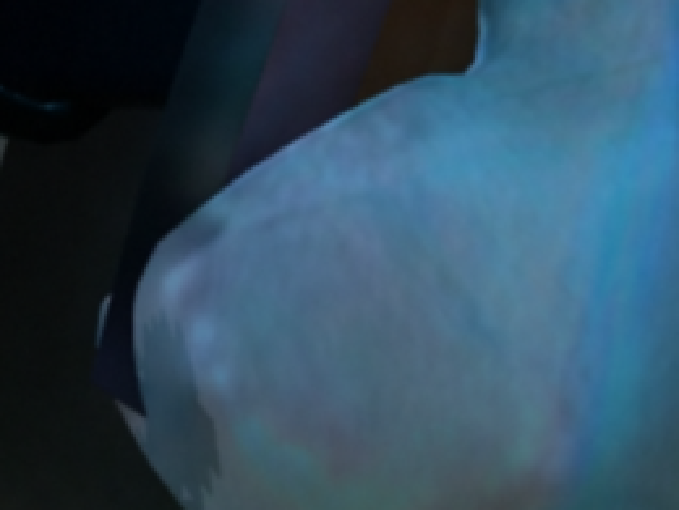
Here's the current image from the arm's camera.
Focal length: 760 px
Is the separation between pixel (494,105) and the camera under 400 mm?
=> yes
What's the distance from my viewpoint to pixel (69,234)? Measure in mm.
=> The depth is 1278 mm.
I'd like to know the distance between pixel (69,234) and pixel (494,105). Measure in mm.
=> 1214 mm or so.
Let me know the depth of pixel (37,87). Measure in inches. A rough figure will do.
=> It's 22 in away.
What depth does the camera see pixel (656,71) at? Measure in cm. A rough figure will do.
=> The camera is 17 cm from pixel (656,71).
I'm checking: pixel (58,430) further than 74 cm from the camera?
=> yes
